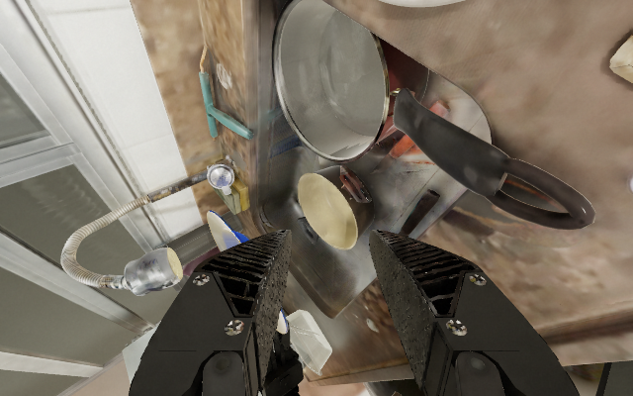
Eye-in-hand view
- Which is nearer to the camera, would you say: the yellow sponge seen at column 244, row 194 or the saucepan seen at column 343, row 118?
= saucepan
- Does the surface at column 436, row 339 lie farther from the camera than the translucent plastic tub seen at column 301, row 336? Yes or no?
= no
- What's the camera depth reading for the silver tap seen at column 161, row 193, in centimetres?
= 49.8
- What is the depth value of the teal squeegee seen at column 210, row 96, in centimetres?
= 44.7
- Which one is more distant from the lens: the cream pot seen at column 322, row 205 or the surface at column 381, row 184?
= cream pot seen at column 322, row 205
